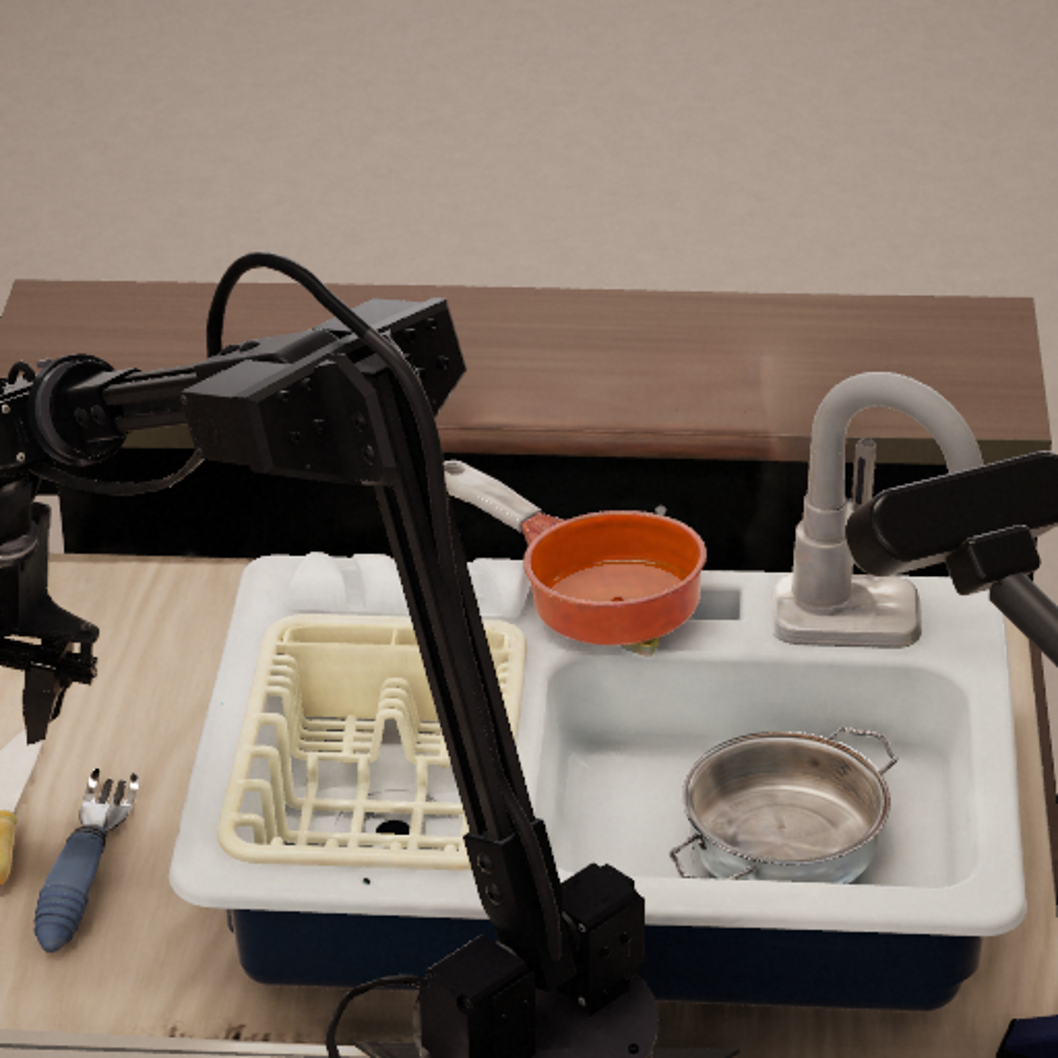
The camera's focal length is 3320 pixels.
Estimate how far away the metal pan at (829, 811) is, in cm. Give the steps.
True span ≈ 10.0 cm
Opposite edges: (682, 799), (890, 807)
Apparent span = √((890 − 682)² + (807 − 799)²) = 208 px
Depth = focal length × true span ÷ apparent span = 3320 × 10.0 ÷ 208 = 159.6 cm
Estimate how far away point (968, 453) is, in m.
1.58
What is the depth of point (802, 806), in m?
1.64
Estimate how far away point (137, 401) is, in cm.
140.2
